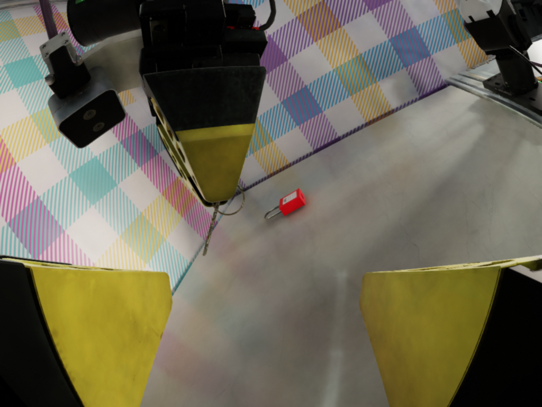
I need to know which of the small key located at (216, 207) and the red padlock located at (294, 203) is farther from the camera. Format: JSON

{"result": "red padlock"}

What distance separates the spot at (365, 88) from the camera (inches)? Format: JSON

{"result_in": 24.5}

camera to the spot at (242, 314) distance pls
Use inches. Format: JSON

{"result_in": 12.7}

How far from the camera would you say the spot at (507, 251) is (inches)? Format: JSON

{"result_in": 6.1}

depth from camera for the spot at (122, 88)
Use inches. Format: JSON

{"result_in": 6.1}

